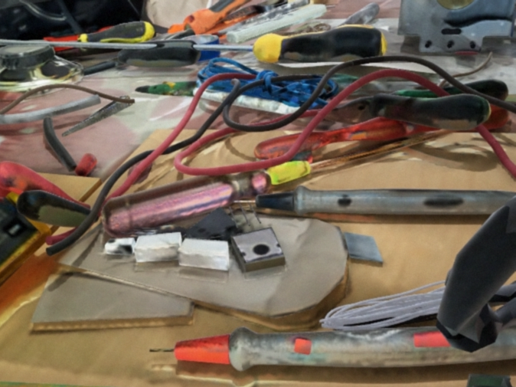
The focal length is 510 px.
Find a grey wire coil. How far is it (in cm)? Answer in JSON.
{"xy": [373, 318], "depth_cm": 20.6}
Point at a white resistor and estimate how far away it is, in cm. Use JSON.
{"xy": [143, 254], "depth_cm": 25.1}
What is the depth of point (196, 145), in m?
0.353
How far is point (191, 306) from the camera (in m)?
0.225
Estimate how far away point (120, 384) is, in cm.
19.6
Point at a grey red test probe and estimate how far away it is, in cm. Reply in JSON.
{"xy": [413, 346], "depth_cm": 18.3}
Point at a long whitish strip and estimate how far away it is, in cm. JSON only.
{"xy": [262, 30], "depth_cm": 57.1}
